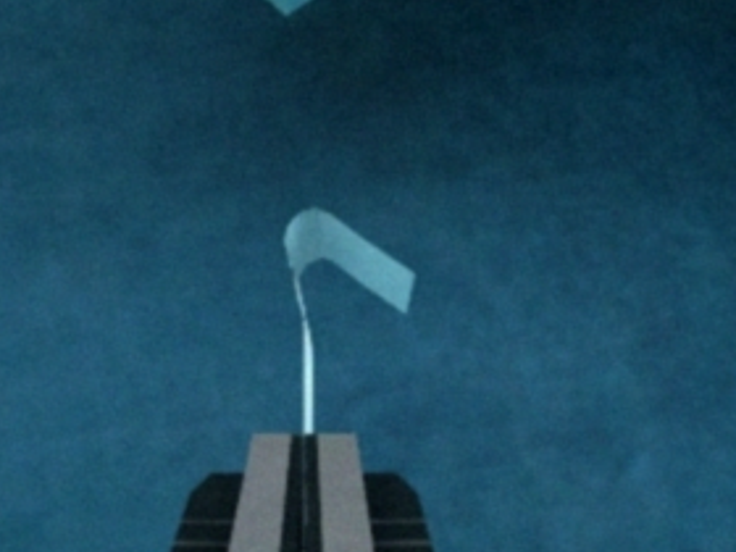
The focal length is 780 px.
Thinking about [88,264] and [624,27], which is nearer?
[88,264]

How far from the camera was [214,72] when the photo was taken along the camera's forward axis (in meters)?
0.26

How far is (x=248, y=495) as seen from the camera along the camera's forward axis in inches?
3.46

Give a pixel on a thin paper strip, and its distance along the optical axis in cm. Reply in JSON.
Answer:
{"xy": [348, 253], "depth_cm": 12.6}

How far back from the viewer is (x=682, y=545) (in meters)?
0.21

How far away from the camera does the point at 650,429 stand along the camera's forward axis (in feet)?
0.73

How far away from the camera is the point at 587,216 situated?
245 millimetres

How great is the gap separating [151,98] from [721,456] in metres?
0.20

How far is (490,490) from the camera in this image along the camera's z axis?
0.21 meters

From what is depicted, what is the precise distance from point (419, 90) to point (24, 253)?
0.451 ft

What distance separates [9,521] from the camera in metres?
0.20

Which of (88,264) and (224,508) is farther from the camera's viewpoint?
(88,264)

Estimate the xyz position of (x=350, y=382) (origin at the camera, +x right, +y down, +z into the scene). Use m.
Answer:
(-0.006, 0.029, 0.222)

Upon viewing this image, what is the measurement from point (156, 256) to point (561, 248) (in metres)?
0.12

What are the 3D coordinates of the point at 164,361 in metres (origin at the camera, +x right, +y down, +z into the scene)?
(-0.059, 0.024, 0.221)

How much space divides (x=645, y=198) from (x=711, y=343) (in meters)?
0.05

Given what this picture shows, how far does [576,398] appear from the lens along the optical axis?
0.734 feet
